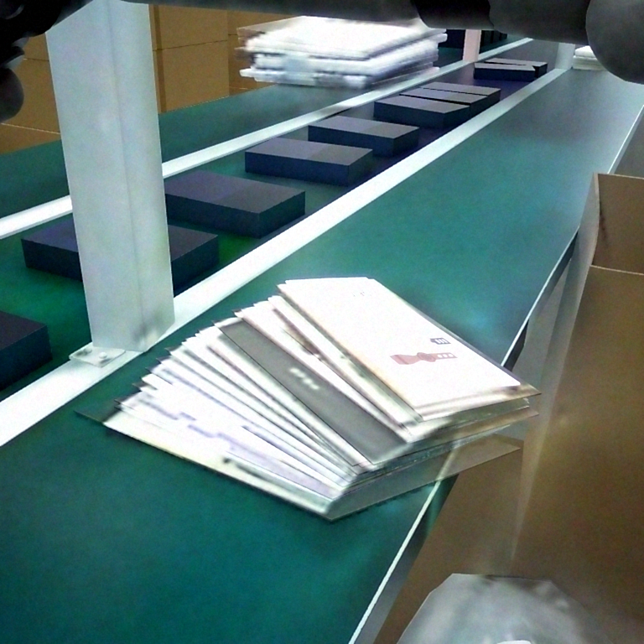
Camera distance of the white post at (92, 114)? Use inches. Tell me briefly. Answer: 18.6 inches or so.
Can you tell how far the dark box at (352, 158) is from the camera? Use inches. Tell me briefly. Answer: Roughly 40.2 inches from the viewpoint.
does the point at (495, 543) exceed 80 inches in distance from the camera Answer: no
Depth-wise, the point at (235, 387) or the point at (591, 455): which comes first? Answer in a sentence. Answer: The point at (235, 387) is closer.
What distance separates the point at (389, 623) from the camera? Use inches. Tell me briefly. Answer: Around 28.5 inches.
